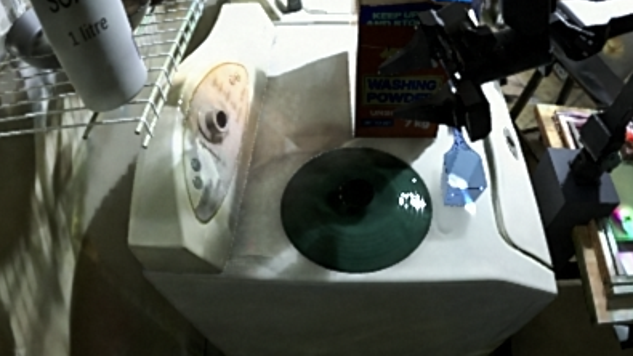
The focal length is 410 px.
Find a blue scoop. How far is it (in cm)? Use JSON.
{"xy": [468, 182], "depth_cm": 68.9}
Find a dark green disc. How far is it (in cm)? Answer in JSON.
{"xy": [326, 196], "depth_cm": 66.1}
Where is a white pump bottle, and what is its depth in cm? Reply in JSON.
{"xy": [76, 13], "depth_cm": 26.9}
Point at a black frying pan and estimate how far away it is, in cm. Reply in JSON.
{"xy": [132, 0], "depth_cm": 48.8}
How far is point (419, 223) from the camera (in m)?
0.637
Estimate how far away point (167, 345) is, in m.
1.060
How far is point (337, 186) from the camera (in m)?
0.673
